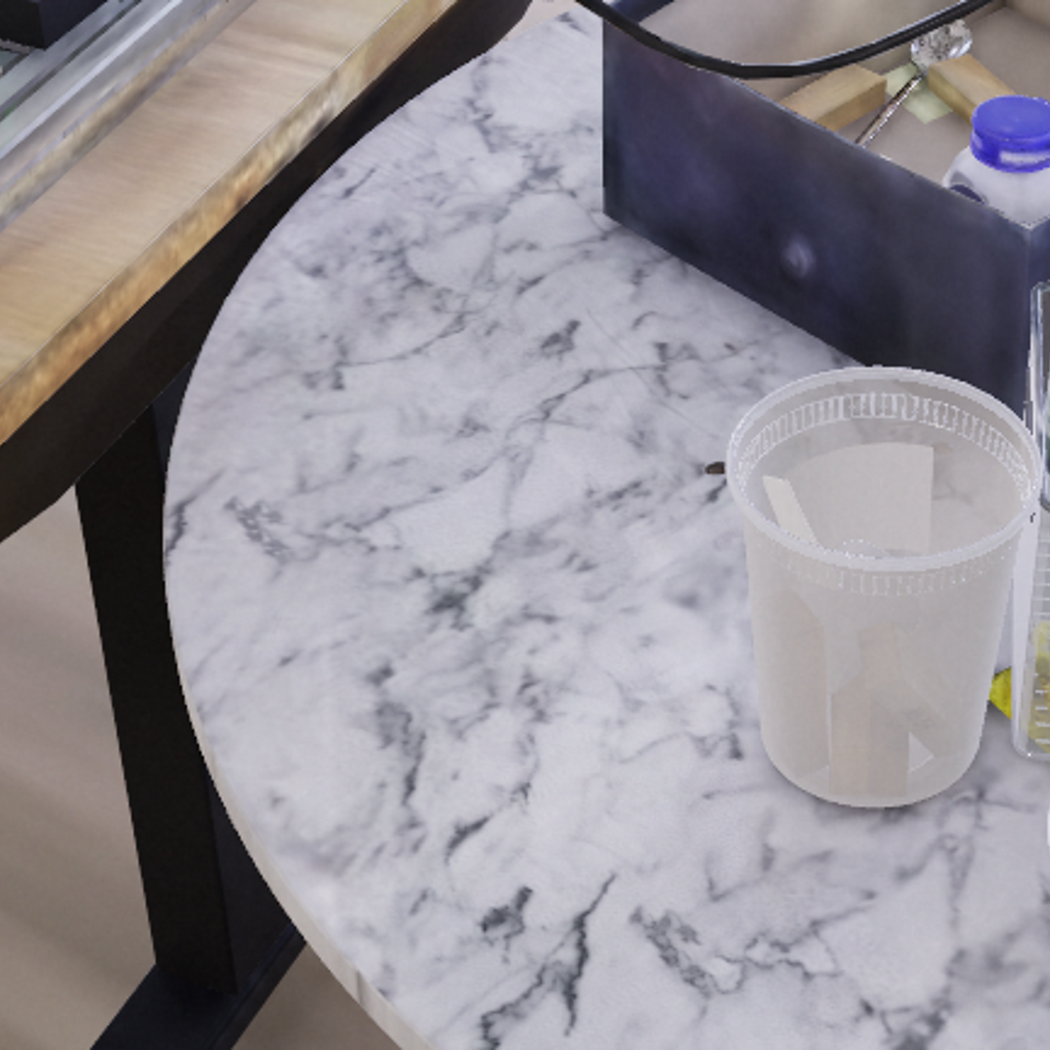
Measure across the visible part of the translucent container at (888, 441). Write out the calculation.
Actual size: about 16.6 cm
Opposite edges: (870, 367), (928, 796)
Apparent size = sqrt((928 - 870)^2 + (796 - 367)^2) = 433 px
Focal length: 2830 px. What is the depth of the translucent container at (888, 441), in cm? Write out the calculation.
Depth = focal length * actual size / apparent size = 2830 * 16.6 / 433 = 108.5 cm
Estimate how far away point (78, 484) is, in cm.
158.0
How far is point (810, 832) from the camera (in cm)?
107.9
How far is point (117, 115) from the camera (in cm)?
134.4
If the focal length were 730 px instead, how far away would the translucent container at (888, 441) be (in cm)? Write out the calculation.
Depth = focal length * actual size / apparent size = 730 * 16.6 / 433 = 28.0 cm
